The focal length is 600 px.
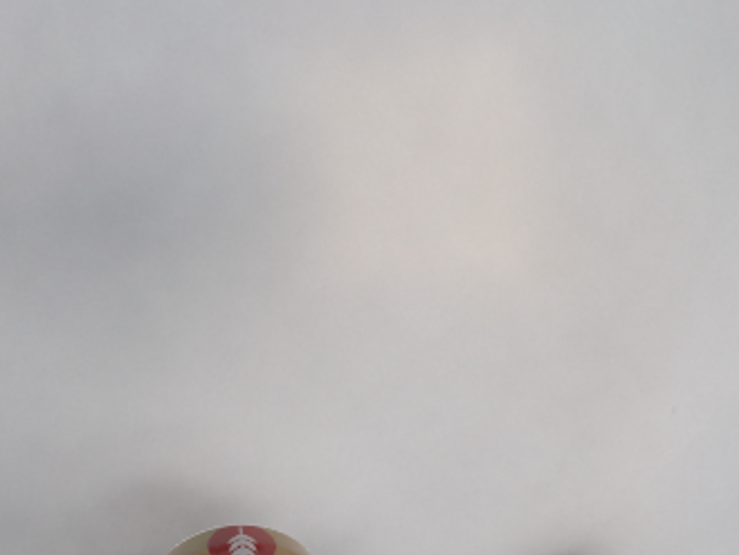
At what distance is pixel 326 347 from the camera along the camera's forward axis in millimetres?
140

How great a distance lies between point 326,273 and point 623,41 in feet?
0.354

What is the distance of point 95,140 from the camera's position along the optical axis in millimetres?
118

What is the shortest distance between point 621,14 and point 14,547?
21.8cm

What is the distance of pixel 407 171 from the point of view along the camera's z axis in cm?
14.0

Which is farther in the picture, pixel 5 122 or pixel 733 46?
pixel 733 46

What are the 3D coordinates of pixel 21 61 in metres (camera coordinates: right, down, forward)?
(-0.076, -0.047, 0.111)

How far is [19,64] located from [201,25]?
4.3 centimetres

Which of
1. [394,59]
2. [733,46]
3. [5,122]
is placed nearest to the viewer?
[5,122]

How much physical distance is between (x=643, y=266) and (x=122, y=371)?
0.143m

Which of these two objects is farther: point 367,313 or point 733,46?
point 733,46

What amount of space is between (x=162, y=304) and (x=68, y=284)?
0.022 metres

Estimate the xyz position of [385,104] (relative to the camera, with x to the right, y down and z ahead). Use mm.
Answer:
(5, -40, 137)

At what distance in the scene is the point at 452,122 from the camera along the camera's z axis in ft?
0.467

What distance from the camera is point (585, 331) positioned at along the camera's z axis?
0.162 metres

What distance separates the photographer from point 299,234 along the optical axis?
5.30 inches

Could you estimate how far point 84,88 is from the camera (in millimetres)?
116

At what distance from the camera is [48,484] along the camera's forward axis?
125mm

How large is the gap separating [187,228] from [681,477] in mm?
180

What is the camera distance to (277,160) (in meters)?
0.131

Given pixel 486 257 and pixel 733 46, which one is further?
pixel 733 46

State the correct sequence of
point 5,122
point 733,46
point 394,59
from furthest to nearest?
point 733,46 → point 394,59 → point 5,122

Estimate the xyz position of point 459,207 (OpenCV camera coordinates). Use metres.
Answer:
(0.022, -0.016, 0.146)
